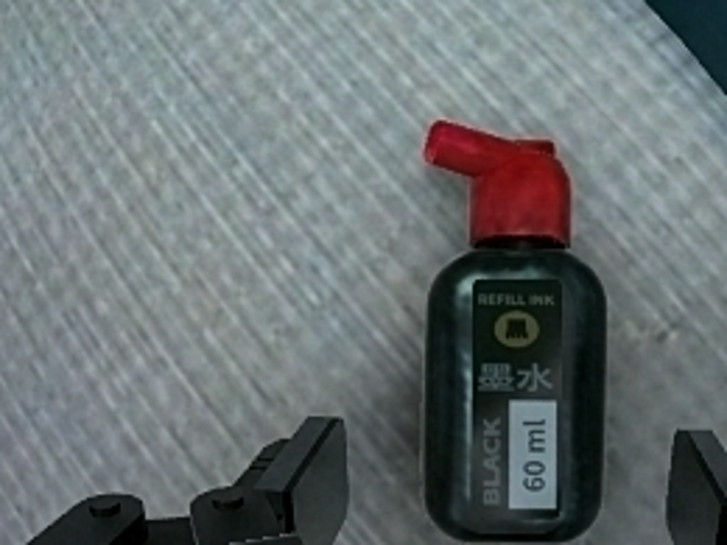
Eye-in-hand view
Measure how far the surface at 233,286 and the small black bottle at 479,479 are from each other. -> 97 mm
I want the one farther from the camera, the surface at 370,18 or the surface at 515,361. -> the surface at 370,18
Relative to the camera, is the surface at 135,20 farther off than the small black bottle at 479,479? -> yes
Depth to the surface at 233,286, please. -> 234 mm
